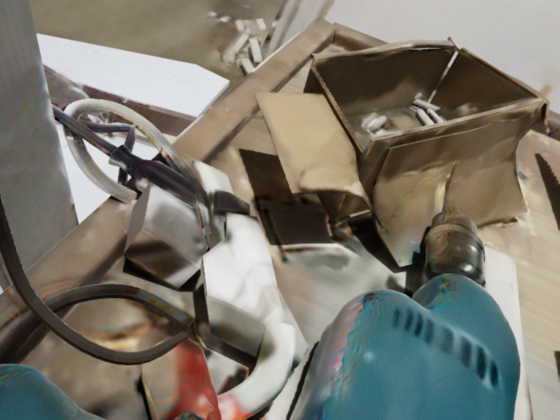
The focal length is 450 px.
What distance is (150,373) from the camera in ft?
0.663

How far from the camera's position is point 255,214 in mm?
299

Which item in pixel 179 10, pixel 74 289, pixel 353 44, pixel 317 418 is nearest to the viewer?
pixel 317 418

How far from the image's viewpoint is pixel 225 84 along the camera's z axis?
830 millimetres

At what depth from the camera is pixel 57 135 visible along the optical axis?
0.252 m

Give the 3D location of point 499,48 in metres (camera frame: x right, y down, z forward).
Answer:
(0.530, -0.390, 1.088)

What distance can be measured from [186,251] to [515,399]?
0.164m

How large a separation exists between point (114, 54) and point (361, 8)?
689 mm

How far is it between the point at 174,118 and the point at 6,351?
69.4cm

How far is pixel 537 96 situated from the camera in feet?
1.025

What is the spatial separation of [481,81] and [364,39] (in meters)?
0.159

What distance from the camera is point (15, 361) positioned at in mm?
205

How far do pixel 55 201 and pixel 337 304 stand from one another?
7.07 inches

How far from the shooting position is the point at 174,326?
0.238m

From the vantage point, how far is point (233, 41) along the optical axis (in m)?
1.541

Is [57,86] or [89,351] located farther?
[57,86]

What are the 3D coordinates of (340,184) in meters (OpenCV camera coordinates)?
(0.034, -0.014, 0.256)

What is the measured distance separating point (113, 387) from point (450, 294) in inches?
6.59

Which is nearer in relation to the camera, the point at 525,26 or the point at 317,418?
the point at 317,418

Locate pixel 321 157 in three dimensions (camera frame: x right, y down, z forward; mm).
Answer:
(24, -30, 261)

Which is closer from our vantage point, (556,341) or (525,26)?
(556,341)

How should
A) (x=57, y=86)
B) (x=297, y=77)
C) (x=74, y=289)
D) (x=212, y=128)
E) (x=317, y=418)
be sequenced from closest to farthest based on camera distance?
(x=317, y=418) → (x=74, y=289) → (x=212, y=128) → (x=297, y=77) → (x=57, y=86)

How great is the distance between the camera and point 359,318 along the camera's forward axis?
0.652ft
